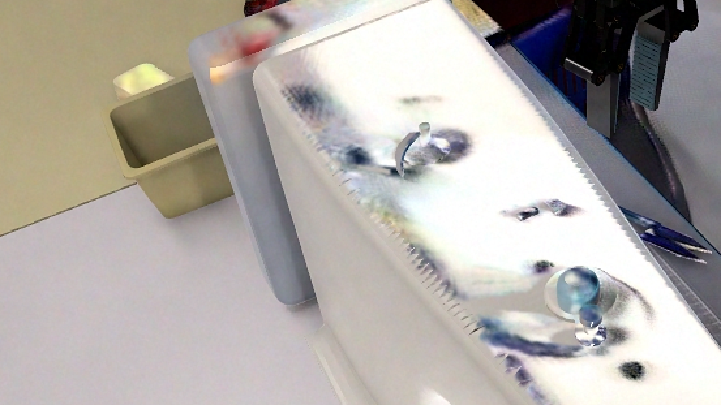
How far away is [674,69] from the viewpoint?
113.9 cm

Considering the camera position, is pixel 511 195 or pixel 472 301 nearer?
pixel 472 301

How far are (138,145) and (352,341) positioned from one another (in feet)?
1.066

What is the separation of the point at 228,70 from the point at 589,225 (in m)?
0.260

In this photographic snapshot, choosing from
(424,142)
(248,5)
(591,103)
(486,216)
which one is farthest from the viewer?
(248,5)

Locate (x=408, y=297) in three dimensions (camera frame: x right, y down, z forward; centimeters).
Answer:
(2.4, 4.8, 55.7)

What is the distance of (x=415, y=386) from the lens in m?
0.627

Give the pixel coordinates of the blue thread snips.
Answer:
[651,236]

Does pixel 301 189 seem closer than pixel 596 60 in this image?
Yes

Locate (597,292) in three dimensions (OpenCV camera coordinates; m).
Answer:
(0.105, 0.040, 0.501)

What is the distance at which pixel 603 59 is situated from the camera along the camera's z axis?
2.588 feet

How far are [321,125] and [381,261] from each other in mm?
99

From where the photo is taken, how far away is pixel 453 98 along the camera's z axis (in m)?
0.631

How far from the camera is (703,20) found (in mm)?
1179

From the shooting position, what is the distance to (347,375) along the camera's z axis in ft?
2.570

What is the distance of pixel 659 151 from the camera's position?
1.112m

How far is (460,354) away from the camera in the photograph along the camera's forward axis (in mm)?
524

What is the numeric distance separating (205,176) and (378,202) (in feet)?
1.208
